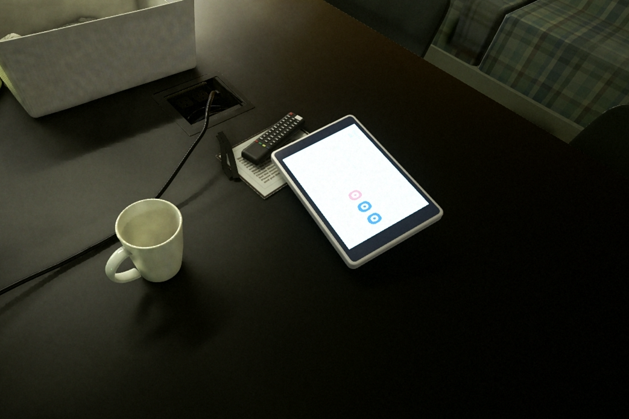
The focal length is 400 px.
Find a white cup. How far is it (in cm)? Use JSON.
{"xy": [151, 236], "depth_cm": 59.6}
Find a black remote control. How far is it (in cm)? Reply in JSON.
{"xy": [288, 123], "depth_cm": 82.8}
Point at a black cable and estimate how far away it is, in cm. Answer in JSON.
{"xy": [47, 269], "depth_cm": 57.0}
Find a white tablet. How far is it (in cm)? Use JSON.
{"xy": [353, 217], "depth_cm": 66.2}
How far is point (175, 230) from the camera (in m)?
0.583
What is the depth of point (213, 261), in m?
0.628
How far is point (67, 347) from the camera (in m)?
0.520
